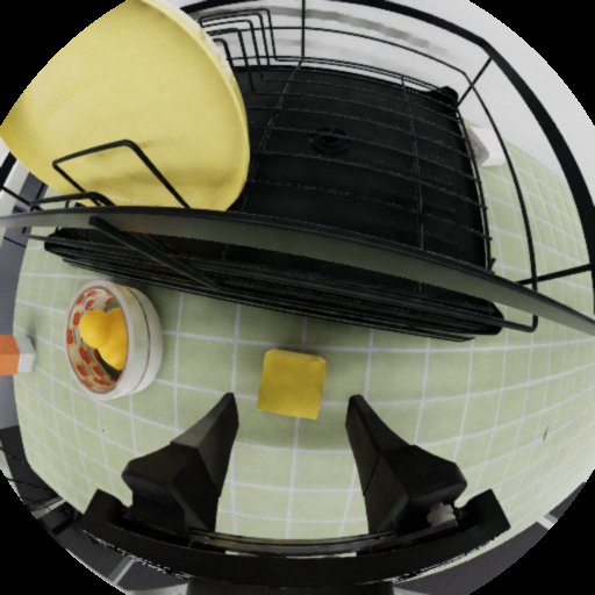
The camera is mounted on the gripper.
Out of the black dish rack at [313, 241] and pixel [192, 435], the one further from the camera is pixel [192, 435].
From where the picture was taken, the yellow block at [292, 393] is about 122 mm away.
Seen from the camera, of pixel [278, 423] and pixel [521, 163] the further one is pixel [521, 163].
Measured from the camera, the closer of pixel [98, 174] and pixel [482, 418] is pixel [98, 174].
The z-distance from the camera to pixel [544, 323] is 157 mm.
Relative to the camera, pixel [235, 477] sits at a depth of 145 mm.
